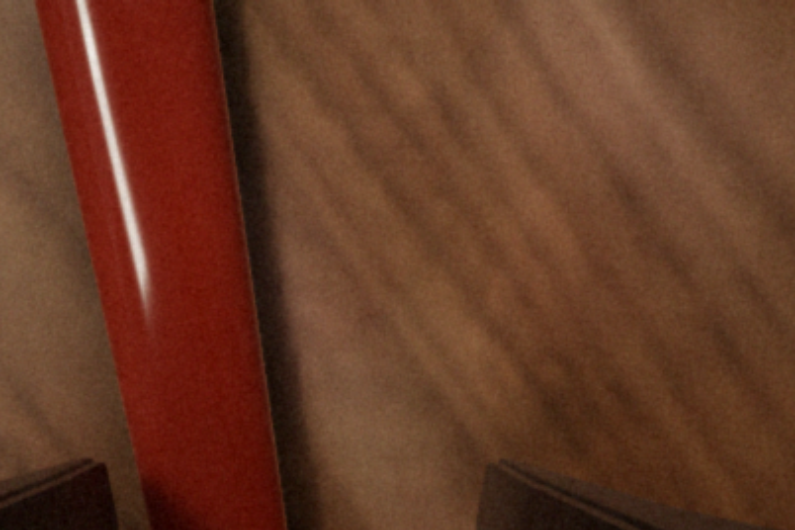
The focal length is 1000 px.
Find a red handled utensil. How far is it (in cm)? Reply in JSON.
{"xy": [157, 93], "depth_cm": 11.1}
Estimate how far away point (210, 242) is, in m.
0.113
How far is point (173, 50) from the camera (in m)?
0.110
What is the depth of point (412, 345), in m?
0.128
